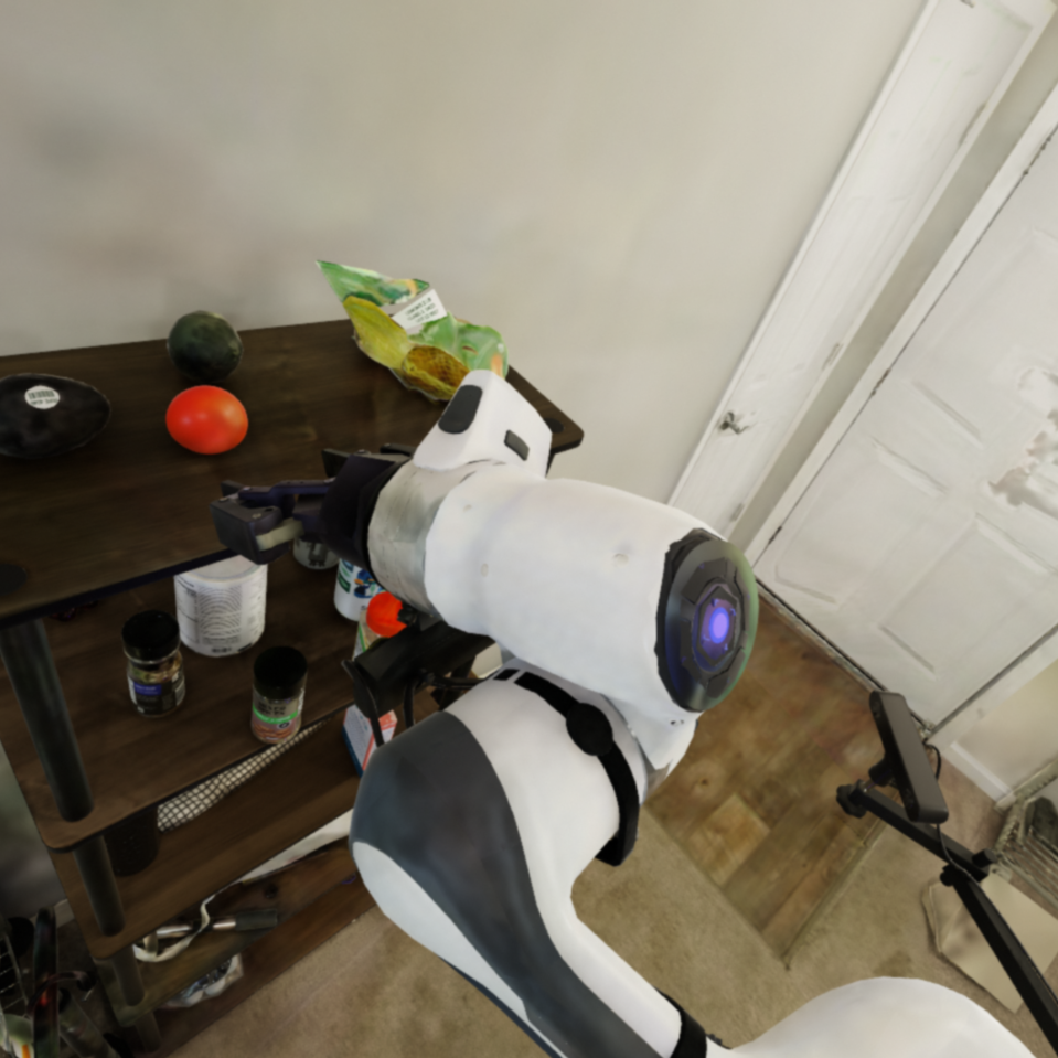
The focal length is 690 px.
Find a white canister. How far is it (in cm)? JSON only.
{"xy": [225, 615], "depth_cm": 80.5}
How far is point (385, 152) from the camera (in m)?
0.86
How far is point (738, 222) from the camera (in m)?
1.48
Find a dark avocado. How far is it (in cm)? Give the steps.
Pixel: (28, 408)
Opposite edges: (31, 458), (45, 374)
Size in pixels = √((45 − 31)² + (458 − 374)²) = 85 px
True size ≈ 6.6 cm
Depth = focal length × true size ÷ size in pixels = 690 × 6.6 ÷ 85 = 53.6 cm
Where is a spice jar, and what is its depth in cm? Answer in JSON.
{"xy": [156, 694], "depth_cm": 74.6}
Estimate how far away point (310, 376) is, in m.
0.73
